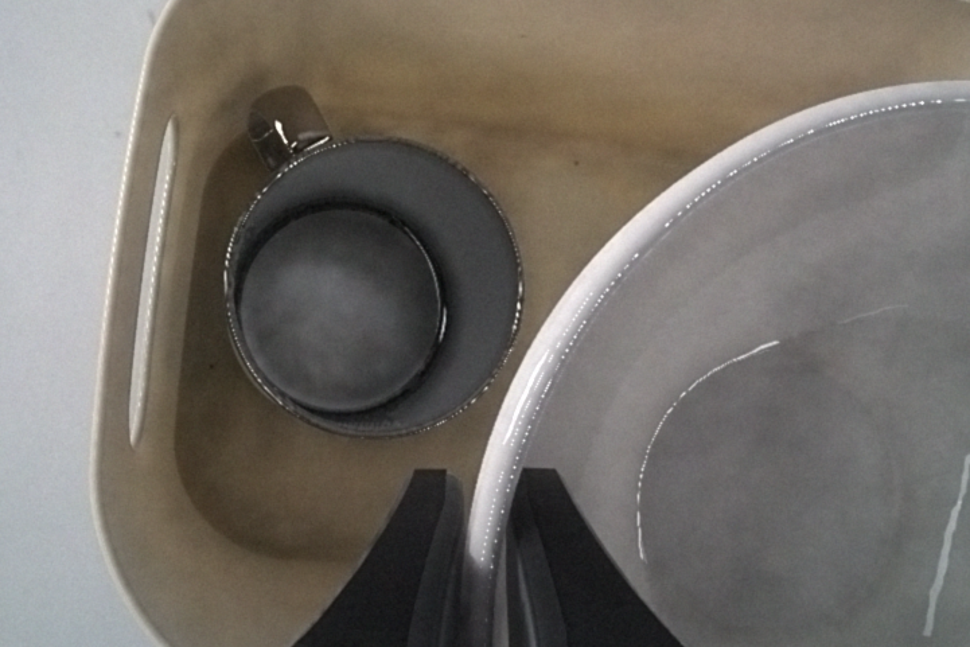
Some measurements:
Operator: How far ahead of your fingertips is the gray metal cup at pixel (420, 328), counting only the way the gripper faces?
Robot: 22 centimeters
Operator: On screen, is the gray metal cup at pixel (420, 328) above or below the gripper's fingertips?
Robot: Above
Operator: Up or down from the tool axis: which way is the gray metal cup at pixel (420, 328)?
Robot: Down
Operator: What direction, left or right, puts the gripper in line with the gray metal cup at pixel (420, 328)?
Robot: Left
